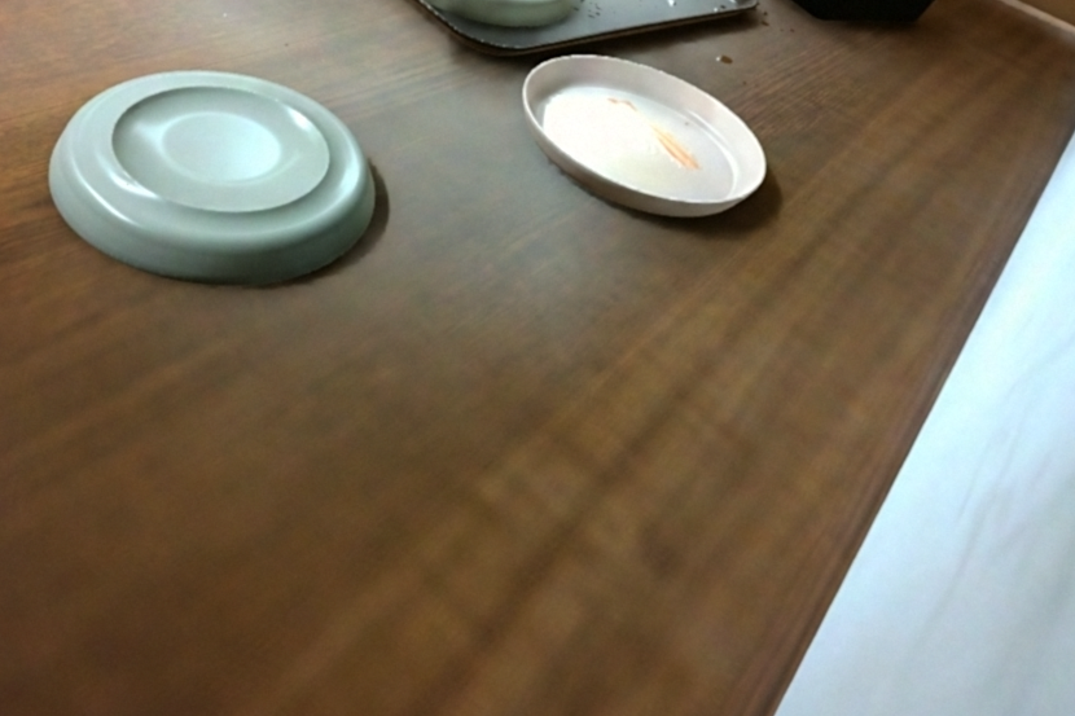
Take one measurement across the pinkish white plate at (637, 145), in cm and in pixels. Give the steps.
True size ≈ 18.4 cm
Opposite edges: (523, 90), (758, 184)
Size in the image = sqrt((758 - 523)^2 + (184 - 90)^2) = 253 px
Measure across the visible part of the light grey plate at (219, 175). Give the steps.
True size ≈ 17.5 cm
Opposite edges: (49, 178), (373, 178)
Size in the image = 373 - 49 = 324 px
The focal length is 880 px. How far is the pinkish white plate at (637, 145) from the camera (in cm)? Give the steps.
Depth = focal length * true size / size in the image = 880 * 18.4 / 253 = 64.0 cm
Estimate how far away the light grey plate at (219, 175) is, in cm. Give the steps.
Depth = focal length * true size / size in the image = 880 * 17.5 / 324 = 47.5 cm
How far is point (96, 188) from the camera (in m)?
0.455
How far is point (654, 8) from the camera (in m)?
0.873
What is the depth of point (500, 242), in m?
0.538
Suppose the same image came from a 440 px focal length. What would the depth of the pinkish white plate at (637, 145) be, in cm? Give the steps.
Depth = focal length * true size / size in the image = 440 * 18.4 / 253 = 32.0 cm
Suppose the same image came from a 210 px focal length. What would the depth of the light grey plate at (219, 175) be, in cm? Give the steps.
Depth = focal length * true size / size in the image = 210 * 17.5 / 324 = 11.3 cm
